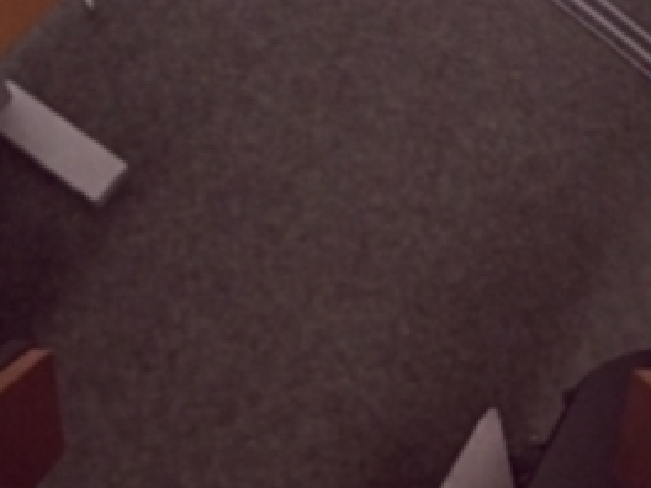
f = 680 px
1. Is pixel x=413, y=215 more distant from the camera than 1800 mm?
nope
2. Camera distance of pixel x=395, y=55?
Roughly 891 mm.
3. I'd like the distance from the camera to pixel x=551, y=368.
775 mm from the camera.
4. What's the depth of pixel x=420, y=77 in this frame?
Its depth is about 884 mm.
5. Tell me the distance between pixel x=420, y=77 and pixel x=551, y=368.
It's about 410 mm.
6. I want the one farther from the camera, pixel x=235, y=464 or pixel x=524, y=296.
Pixel x=524, y=296, by depth.
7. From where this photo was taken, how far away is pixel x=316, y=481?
It's roughly 693 mm from the lens.
